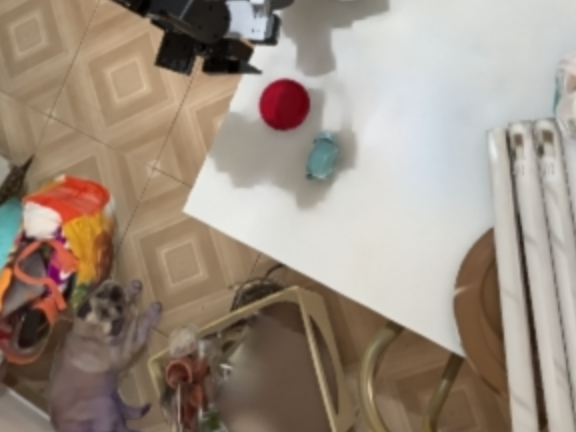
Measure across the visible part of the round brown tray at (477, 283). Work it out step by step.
Real span ~ 7.6 cm
Edges: (454, 318), (501, 313)
Apparent span = sqrt((501 - 454)**2 + (318 - 313)**2) = 47 px
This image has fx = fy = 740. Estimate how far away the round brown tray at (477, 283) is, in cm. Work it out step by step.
Depth = focal length * real span / apparent span = 740 * 7.6 / 47 = 119.7 cm
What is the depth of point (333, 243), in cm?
131.0
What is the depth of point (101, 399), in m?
2.153
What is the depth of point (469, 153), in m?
1.249
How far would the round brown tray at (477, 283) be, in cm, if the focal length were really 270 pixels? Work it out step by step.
Depth = focal length * real span / apparent span = 270 * 7.6 / 47 = 43.7 cm
